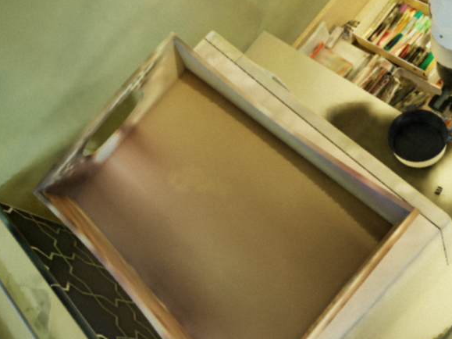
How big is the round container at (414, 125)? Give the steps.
Actual size ≈ 11.1 cm
Opposite edges: (391, 124), (444, 151)
Size in pixels = √((444 − 391)² + (151 − 124)²) = 59 px
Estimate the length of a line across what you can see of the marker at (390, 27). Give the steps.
Actual size ≈ 12.9 cm
Opposite edges: (378, 46), (406, 4)
Size in pixels = √((406 − 378)² + (46 − 4)²) = 50 px
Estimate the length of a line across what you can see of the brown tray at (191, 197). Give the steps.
Actual size ≈ 34.6 cm
Opposite edges: (139, 307), (288, 125)
Size in pixels = √((288 − 139)² + (307 − 125)²) = 235 px
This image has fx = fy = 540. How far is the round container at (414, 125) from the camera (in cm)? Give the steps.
Depth = focal length × actual size / size in pixels = 540 × 11.1 / 59 = 101.6 cm
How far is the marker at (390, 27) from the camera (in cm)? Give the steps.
Depth = focal length × actual size / size in pixels = 540 × 12.9 / 50 = 139.3 cm
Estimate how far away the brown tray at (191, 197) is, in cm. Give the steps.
Depth = focal length × actual size / size in pixels = 540 × 34.6 / 235 = 79.5 cm
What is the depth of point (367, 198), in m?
0.740
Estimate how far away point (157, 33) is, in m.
1.077
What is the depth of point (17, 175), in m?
1.032
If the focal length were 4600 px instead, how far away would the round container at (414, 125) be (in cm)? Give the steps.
Depth = focal length × actual size / size in pixels = 4600 × 11.1 / 59 = 865.4 cm
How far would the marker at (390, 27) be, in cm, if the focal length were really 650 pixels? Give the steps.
Depth = focal length × actual size / size in pixels = 650 × 12.9 / 50 = 167.7 cm
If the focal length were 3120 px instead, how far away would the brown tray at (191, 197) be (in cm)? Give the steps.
Depth = focal length × actual size / size in pixels = 3120 × 34.6 / 235 = 459.4 cm
